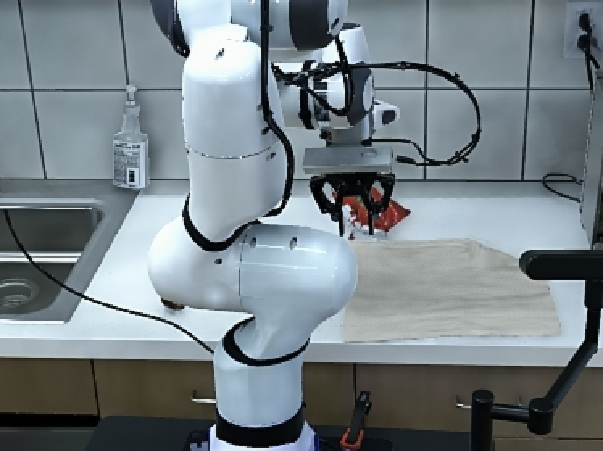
Prompt: Camera distance of the beige cloth at (458, 289)?
Response: That's 1.84 m.

Prompt: Measure the point at (548, 81) to the beige cloth at (458, 289), straight line.
Response: Best guess: 0.54 m.

Prompt: In terms of distance to the camera, which is greater: the point at (192, 289) or the point at (431, 195)?
Response: Looks like the point at (431, 195).

Prompt: Give the range difference of the point at (479, 165) relative to the point at (220, 42).
Response: 1.09 m more distance.

Prompt: Q: distance between the point at (542, 223) and the point at (315, 252)?
Response: Roughly 0.92 m.

Prompt: Q: distance between the point at (431, 195) and the point at (220, 42)?
Response: Best guess: 1.12 m.

Prompt: How much distance separates the camera from the point at (315, 252)?
Response: Depth: 1.25 m.

Prompt: Less than 1 m between the lens and the point at (542, 223)? (yes/no)
Response: No.

